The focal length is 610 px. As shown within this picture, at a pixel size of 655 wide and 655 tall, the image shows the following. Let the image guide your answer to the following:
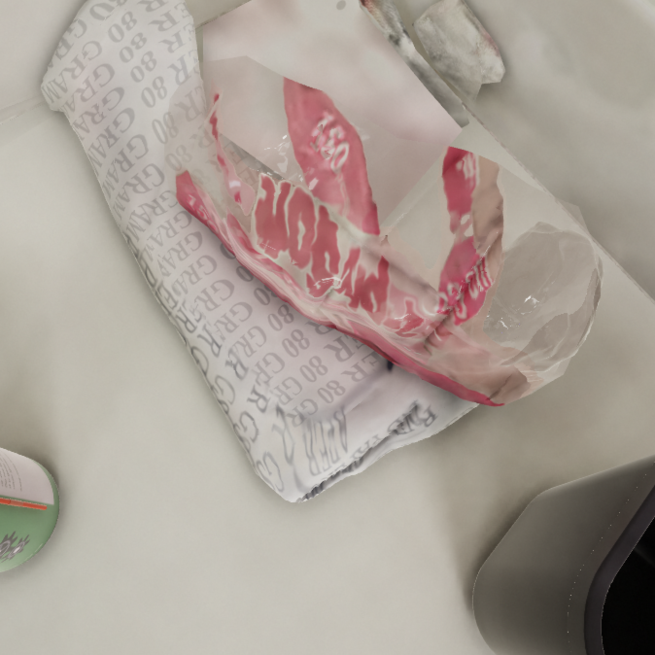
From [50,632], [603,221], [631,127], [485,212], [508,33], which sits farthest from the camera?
[603,221]

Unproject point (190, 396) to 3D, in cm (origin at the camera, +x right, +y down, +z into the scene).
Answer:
(-8.4, 4.3, 37.5)

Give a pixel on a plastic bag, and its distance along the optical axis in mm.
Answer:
(372,186), 313 mm

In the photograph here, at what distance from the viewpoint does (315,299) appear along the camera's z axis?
0.31 meters

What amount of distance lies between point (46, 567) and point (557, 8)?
0.43 metres

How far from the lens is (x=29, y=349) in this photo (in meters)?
0.38

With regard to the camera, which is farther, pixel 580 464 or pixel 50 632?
pixel 580 464

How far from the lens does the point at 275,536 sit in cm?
35.2

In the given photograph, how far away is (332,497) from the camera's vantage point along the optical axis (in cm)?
36.3

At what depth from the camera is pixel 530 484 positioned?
0.38 m

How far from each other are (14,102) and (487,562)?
0.42m

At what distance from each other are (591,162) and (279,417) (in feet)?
0.87

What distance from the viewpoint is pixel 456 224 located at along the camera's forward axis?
0.29 meters

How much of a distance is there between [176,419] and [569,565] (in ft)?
0.76

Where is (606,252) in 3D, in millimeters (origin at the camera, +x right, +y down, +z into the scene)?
(202, -54, 438)

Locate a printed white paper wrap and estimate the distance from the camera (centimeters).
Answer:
(347,408), 34.0 centimeters

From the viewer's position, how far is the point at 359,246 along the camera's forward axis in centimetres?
30.0

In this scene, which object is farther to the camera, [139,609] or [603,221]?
[603,221]

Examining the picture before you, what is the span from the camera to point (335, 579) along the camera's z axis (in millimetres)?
348
